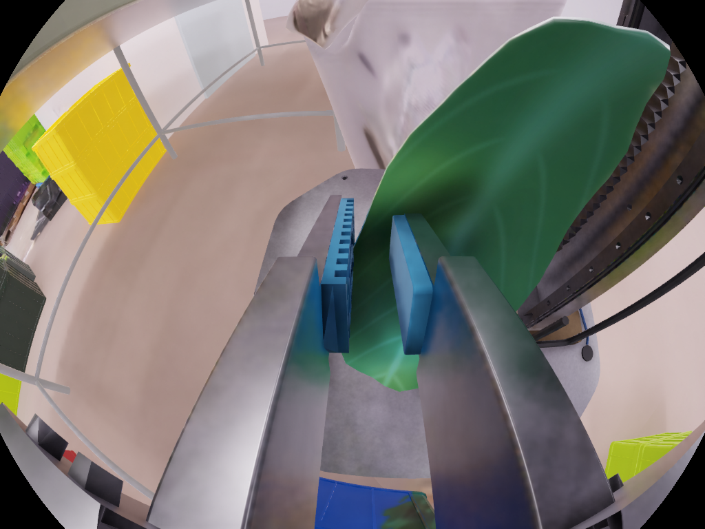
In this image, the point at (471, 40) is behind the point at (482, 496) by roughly 198 mm.
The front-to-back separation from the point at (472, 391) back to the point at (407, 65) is 298 mm.
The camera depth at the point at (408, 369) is 106 mm.
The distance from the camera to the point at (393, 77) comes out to 357 mm.
